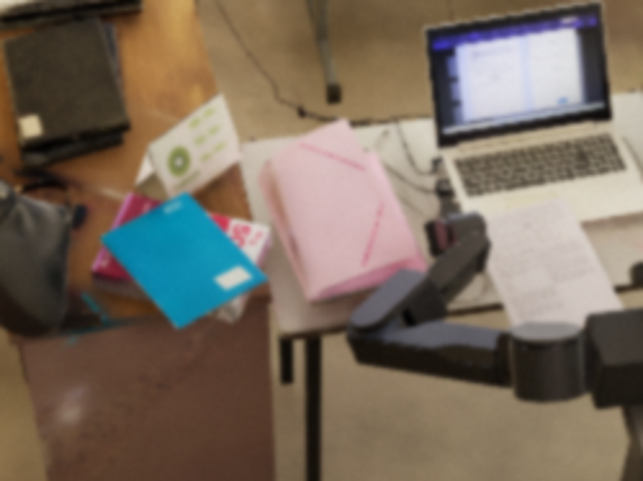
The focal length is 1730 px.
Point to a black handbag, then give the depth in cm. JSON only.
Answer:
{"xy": [9, 266], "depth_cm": 319.8}

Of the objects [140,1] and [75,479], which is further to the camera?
[140,1]

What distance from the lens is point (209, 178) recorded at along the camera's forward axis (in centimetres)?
349.4

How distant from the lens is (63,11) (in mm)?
3811

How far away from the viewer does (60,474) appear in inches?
140.80

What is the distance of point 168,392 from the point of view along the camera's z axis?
3.465 meters

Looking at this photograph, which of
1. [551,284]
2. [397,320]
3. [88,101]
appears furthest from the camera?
[88,101]

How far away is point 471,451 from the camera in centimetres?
397.8

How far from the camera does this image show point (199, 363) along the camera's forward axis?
3.424m

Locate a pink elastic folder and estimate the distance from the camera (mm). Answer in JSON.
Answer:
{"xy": [299, 186], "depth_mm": 3376}

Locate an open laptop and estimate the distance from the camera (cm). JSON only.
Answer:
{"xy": [538, 78], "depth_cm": 359.6}

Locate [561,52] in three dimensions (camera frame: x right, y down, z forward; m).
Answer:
(0.498, -0.388, 3.595)

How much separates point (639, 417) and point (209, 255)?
91.0 cm

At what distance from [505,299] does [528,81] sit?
0.524 meters

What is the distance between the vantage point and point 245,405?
3.550 meters

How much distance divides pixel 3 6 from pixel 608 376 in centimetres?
168.9

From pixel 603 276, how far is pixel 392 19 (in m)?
1.813

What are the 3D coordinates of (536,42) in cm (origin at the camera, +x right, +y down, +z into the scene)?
(44.3, -40.8, 358.0)

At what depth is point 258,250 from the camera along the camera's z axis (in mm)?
3312

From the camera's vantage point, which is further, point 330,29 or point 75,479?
point 330,29
